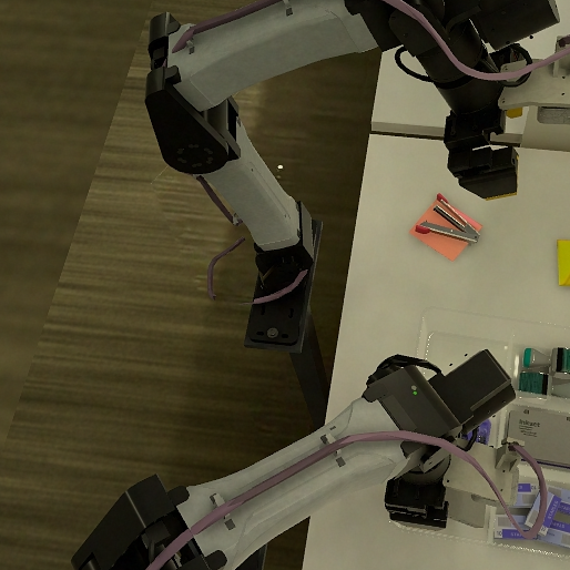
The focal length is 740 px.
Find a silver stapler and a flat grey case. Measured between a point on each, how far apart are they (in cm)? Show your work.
Silver stapler: pixel (466, 233), depth ≈ 110.2 cm
Flat grey case: pixel (560, 429), depth ≈ 95.7 cm
Difference in the image plane ≈ 28.5 cm
Depth difference = 110.2 - 95.7 = 14.5 cm
Distance = sqrt(difference in the image plane^2 + depth difference^2) = sqrt(28.5^2 + 14.5^2) = 32.0 cm
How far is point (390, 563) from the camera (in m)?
0.92
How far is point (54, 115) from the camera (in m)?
2.31
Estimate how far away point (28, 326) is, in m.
2.01
